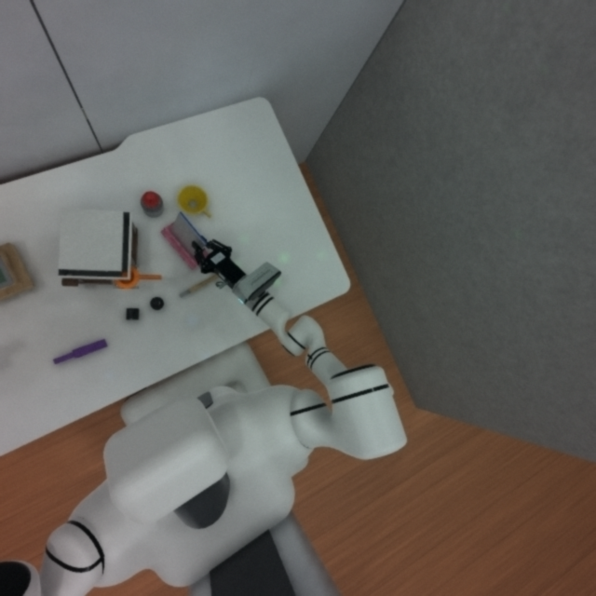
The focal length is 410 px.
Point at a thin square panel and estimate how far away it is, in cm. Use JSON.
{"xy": [186, 232], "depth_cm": 96.8}
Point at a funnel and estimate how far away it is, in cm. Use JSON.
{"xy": [190, 193], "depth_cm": 102.7}
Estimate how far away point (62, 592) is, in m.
0.457
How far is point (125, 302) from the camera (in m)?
0.992
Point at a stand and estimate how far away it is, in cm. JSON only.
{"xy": [84, 256], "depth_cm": 84.9}
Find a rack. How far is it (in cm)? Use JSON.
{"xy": [186, 257], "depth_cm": 103.1}
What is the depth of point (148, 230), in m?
1.022
